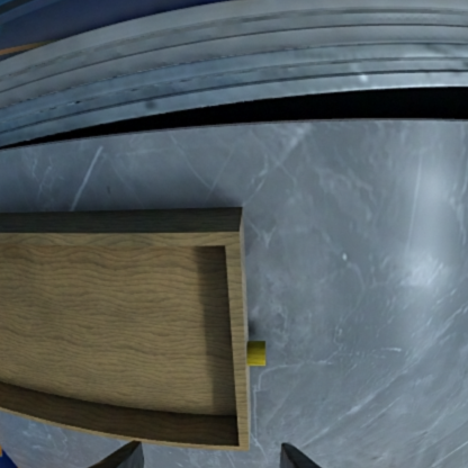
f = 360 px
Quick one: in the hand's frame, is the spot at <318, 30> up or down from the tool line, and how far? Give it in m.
Up 0.213m

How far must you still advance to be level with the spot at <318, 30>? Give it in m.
0.105m

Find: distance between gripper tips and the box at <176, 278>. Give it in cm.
13.5cm

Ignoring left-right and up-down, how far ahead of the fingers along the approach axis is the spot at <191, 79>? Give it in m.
0.109m

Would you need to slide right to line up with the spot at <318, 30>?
Yes

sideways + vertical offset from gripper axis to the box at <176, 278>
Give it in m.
Left 0.028m / up 0.045m

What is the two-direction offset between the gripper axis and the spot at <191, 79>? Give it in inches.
Left 0.6in / up 7.0in

